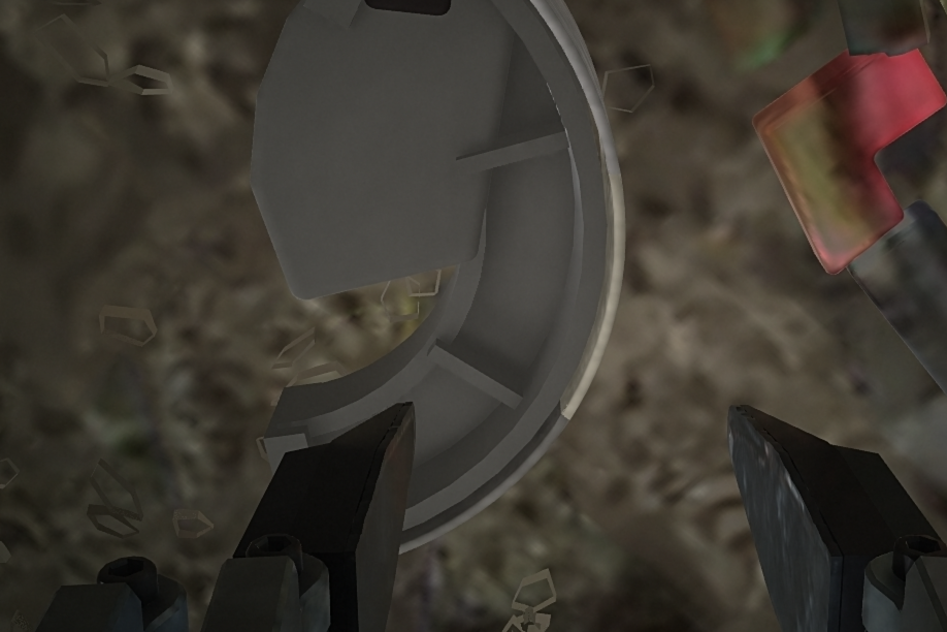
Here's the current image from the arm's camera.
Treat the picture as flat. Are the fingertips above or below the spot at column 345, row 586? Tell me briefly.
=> In the picture, the fingertips are above the spot at column 345, row 586.
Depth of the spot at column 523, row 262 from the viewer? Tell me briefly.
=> Around 211 mm.
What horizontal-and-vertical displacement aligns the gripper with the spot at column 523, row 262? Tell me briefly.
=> Adjust 8 mm to the left and 15 mm up.
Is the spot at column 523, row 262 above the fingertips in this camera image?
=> Yes.
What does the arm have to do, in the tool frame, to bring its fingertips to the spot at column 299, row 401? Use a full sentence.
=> It's 52 mm to the left, 15 mm down and 48 mm forward.
